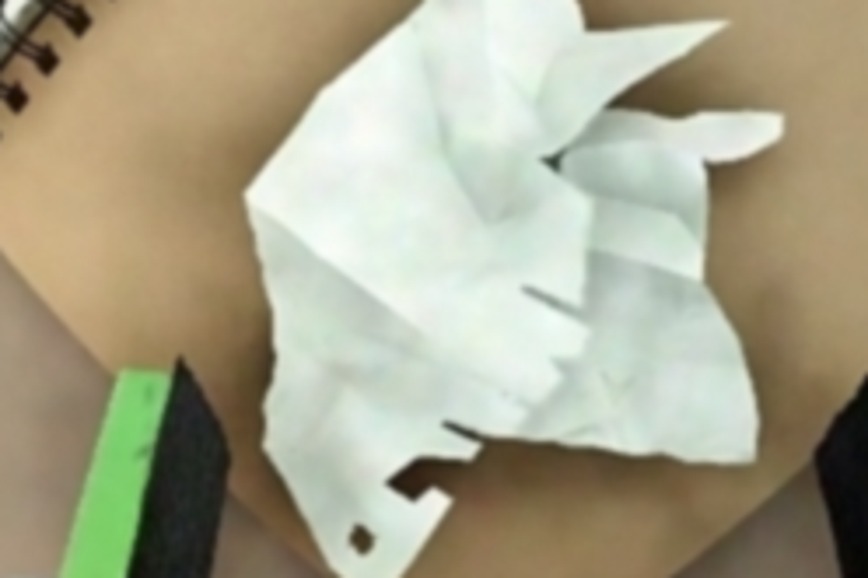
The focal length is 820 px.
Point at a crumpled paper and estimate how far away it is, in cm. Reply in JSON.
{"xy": [383, 250], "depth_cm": 8.5}
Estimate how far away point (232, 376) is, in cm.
12.4
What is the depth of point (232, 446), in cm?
12.5
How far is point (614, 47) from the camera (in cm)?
9.1
